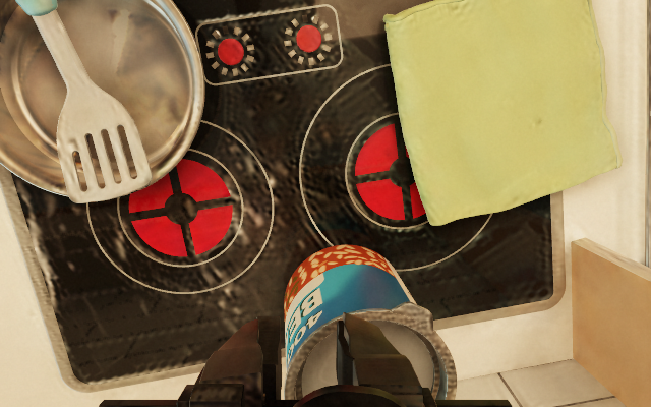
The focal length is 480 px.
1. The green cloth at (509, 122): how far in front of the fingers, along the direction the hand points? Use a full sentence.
The gripper's remaining advance to be level with the green cloth is 8.8 centimeters.
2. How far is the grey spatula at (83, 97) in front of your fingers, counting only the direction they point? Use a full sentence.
The axial distance from the jaws to the grey spatula is 5.3 centimeters.
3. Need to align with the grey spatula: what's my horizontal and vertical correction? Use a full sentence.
Relative to where the gripper currently aims, the grey spatula lies 9.6 centimeters to the left and 9.0 centimeters up.
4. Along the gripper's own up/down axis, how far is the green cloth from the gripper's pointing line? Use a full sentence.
In end-effector coordinates, the vertical delta from the gripper's pointing axis to the green cloth is 8.2 centimeters up.
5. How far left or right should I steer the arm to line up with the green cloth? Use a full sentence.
Taken left-right from the claw, the green cloth is located 9.5 centimeters to the right.
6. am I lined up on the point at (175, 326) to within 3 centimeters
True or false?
False
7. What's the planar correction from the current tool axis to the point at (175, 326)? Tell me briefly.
It's 7.4 centimeters to the left and 2.3 centimeters down.
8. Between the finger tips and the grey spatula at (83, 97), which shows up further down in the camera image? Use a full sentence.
In the camera image, the finger tips appear further down.
